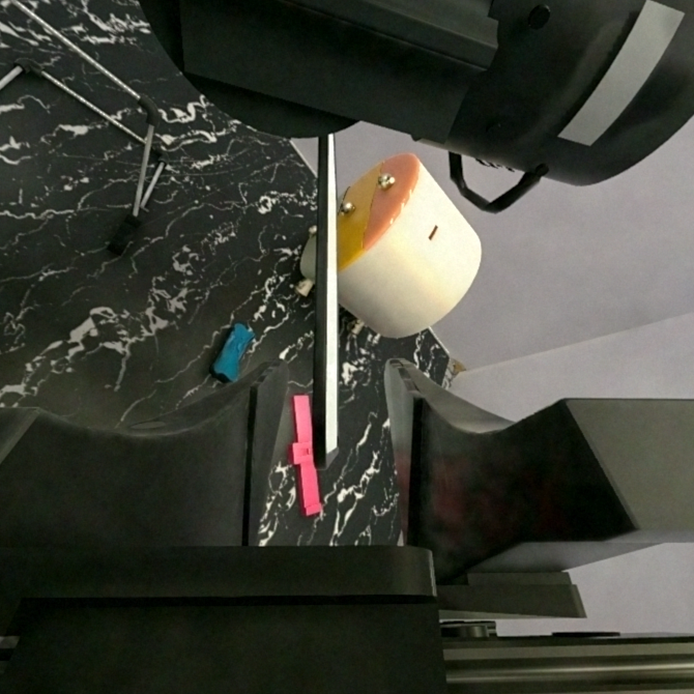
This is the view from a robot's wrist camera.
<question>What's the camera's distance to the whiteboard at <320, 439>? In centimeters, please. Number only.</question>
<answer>14.6</answer>
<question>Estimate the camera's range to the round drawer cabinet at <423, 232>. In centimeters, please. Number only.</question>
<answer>45.0</answer>
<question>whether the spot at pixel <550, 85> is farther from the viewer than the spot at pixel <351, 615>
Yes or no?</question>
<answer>yes</answer>
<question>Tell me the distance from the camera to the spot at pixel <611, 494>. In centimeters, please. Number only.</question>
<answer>3.0</answer>
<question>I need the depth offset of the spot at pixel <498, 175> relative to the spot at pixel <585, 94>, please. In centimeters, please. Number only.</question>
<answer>54.2</answer>
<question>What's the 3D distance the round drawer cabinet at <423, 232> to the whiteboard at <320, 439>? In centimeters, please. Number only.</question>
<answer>37.5</answer>
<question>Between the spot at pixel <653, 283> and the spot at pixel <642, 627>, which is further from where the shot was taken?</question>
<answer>spot at pixel <653, 283></answer>
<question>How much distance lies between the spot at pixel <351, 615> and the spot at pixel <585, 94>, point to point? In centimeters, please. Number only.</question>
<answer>10.2</answer>
